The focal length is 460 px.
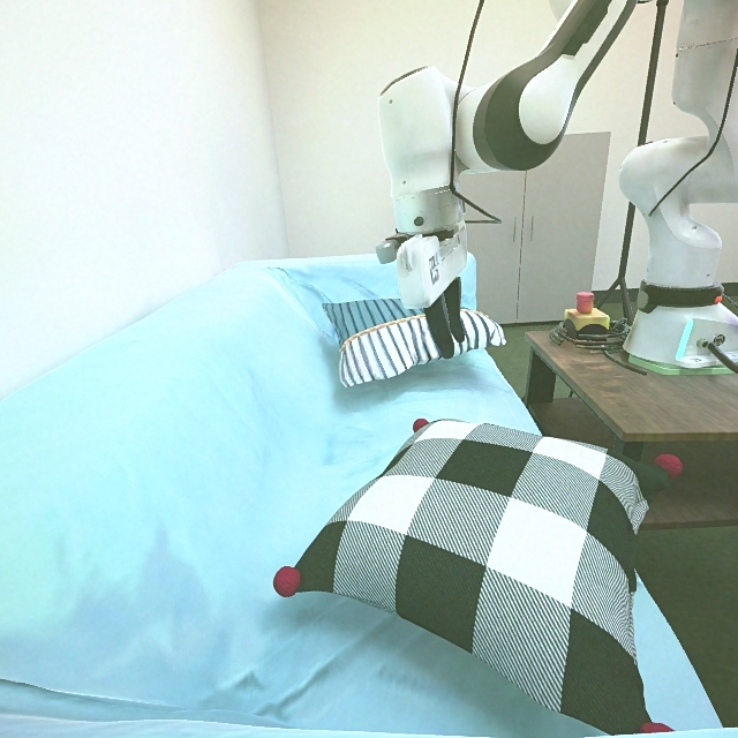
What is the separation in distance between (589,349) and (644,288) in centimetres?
17.7

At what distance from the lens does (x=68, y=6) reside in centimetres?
92.7

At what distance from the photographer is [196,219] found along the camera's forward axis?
153.9cm

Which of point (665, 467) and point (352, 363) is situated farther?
point (352, 363)

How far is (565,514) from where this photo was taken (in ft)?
1.528

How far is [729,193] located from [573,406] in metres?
0.568

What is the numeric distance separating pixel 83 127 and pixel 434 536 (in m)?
1.058

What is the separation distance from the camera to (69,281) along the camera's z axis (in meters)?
0.883

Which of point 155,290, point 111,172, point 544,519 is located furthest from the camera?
point 155,290

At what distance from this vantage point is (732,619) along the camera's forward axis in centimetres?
101.3

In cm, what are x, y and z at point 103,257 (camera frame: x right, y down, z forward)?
(-57.7, -24.1, 99.6)

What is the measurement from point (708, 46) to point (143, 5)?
4.439 ft

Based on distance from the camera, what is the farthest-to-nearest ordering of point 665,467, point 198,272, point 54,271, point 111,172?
point 198,272, point 111,172, point 54,271, point 665,467

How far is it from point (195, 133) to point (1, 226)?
1.026 meters

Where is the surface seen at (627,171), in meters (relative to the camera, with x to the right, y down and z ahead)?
(0.469, -0.358, 0.832)

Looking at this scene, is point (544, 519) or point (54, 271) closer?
point (544, 519)

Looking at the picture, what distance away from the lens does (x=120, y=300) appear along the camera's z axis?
1.054 meters

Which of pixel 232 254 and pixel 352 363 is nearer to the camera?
pixel 352 363

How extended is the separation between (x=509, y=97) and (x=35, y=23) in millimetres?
898

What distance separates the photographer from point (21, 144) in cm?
77.9

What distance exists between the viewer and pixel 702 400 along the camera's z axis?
77.1 cm

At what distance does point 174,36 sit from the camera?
144.4 cm

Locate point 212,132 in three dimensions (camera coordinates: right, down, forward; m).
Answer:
(-0.595, -0.903, 1.750)
